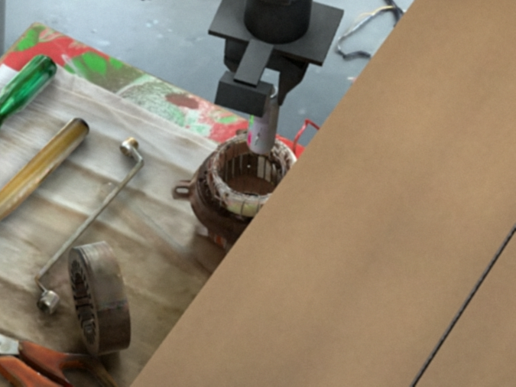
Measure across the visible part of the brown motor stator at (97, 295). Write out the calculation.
Actual span: about 9.6 cm
Edges: (87, 244), (110, 352)
Apparent span = sqrt((110 - 87)^2 + (352 - 244)^2) = 110 px
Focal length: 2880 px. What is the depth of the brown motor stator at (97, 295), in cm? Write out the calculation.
Distance = focal length * actual span / apparent span = 2880 * 9.6 / 110 = 251.3 cm
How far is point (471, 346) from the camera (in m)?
2.01
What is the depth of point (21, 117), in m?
2.75
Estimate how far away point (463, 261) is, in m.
2.06
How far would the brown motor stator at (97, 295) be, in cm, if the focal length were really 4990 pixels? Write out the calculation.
Distance = focal length * actual span / apparent span = 4990 * 9.6 / 110 = 435.5 cm
